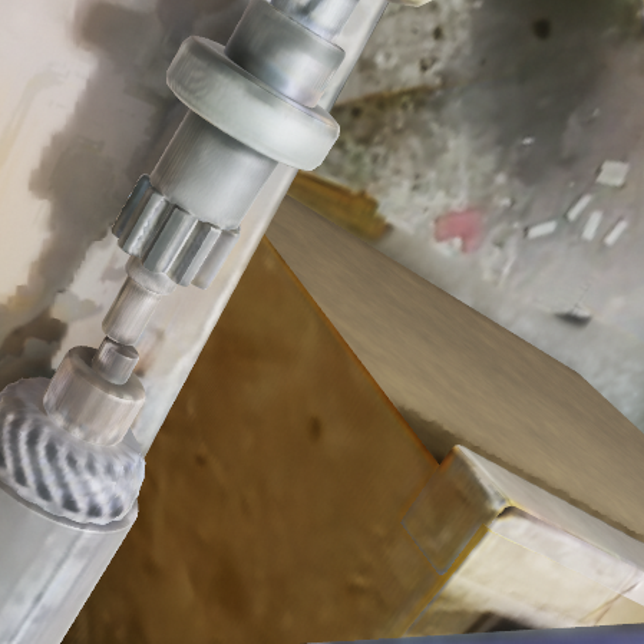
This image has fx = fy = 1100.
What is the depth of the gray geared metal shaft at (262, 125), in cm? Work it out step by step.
True span: about 4.1 cm
Endpoints: (173, 58), (316, 166)
Span in the image = sqrt((316 - 173)^2 + (166 - 58)^2) = 179 px
Depth = focal length * true span / span in the image = 1100 * 4.1 / 179 = 25.2 cm
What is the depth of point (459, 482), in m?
0.41
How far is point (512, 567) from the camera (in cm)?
39.9
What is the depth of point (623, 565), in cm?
41.7
